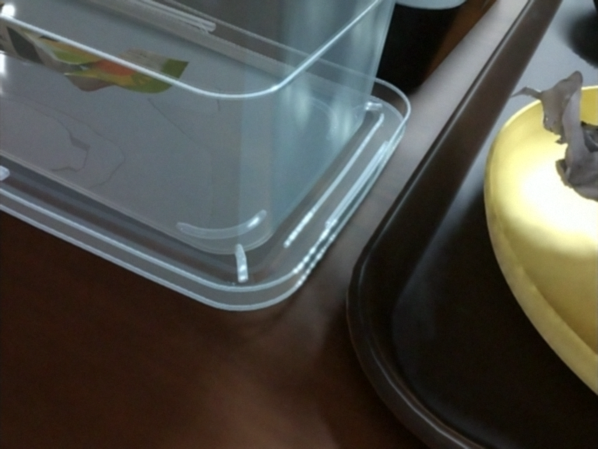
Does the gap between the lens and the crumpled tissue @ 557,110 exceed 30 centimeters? No
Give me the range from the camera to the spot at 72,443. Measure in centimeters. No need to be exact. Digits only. 14
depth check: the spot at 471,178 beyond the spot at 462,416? Yes
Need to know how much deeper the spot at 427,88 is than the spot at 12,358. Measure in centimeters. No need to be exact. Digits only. 12
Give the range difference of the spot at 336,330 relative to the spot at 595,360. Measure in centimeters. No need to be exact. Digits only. 3
